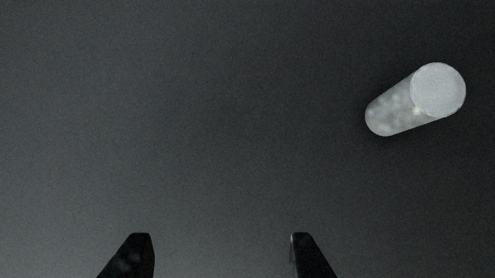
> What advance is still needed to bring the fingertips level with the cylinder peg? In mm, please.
38 millimetres
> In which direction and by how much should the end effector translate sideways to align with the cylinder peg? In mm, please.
right: 54 millimetres
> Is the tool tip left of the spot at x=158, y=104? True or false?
false
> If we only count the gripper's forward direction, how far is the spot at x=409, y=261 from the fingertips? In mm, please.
35 millimetres
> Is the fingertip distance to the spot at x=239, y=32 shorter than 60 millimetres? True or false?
false
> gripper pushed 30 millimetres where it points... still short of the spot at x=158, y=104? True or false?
true
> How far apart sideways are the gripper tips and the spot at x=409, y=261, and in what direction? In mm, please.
right: 69 millimetres
